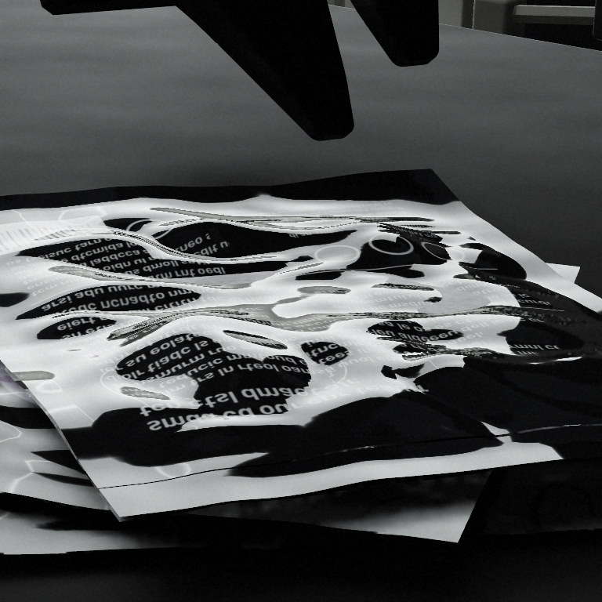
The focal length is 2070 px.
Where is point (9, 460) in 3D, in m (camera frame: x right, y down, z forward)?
(-0.050, 0.027, 0.354)

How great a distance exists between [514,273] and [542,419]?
91 millimetres

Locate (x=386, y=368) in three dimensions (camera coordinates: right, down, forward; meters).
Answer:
(0.015, 0.012, 0.369)

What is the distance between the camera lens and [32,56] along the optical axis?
70.2 cm

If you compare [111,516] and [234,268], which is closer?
[111,516]

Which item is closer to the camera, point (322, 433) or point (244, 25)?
point (322, 433)

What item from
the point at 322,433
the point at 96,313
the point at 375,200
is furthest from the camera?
the point at 375,200

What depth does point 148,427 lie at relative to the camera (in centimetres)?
34.5

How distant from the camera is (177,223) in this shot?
44.8cm

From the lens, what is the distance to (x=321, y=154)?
59.4 cm

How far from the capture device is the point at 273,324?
1.284ft

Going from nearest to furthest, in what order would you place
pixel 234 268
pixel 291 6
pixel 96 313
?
pixel 96 313 < pixel 234 268 < pixel 291 6

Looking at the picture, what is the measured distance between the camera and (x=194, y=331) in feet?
1.231

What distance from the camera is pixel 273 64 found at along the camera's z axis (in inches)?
19.77

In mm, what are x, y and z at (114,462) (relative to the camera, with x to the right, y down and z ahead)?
(-30, 26, 335)

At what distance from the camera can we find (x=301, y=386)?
36.2 cm

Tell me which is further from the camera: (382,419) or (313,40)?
(313,40)

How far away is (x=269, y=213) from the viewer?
469mm

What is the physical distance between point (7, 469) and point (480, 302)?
0.111 metres

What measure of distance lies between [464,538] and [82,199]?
0.490 feet

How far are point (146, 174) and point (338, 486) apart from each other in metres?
0.250

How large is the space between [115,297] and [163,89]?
0.876 ft

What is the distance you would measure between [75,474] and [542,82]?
38.0cm
